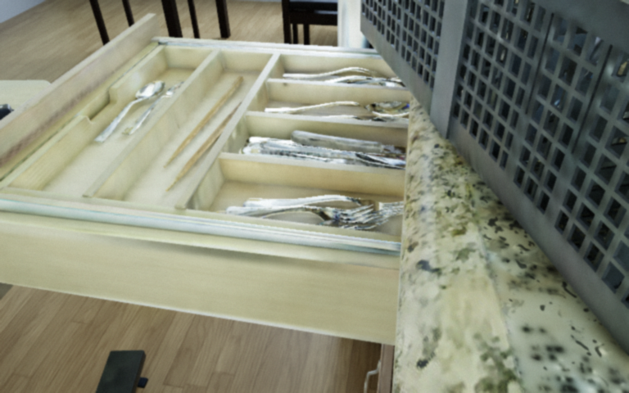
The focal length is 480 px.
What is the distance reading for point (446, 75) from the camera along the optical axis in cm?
35.5

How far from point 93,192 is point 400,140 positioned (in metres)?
0.335

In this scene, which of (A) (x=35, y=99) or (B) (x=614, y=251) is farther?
(A) (x=35, y=99)

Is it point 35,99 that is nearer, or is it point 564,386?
point 564,386

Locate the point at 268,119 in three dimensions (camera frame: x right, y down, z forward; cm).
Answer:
(-5.6, -9.3, 58.0)

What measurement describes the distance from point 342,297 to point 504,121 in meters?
0.205

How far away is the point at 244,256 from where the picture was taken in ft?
1.350

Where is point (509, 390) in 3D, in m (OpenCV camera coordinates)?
(0.088, 0.087, 0.215)

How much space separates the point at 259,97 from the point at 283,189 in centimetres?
17.6

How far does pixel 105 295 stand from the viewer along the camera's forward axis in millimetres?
493

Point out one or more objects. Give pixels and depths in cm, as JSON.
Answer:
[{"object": "silver knife", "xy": [305, 137], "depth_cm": 56.2}, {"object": "brown chopstick", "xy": [187, 139], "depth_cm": 58.8}, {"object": "silver spoon", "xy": [150, 90], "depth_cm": 70.4}, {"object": "silver utensil", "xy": [341, 154], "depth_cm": 54.3}]

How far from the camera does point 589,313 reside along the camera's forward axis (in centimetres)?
24.6

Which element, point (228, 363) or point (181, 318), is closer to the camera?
point (228, 363)

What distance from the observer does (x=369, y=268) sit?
0.390 meters

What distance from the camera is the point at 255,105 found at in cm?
62.1

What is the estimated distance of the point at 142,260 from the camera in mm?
444

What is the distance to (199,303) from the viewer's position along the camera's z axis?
1.536 ft

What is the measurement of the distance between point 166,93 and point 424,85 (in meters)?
0.416
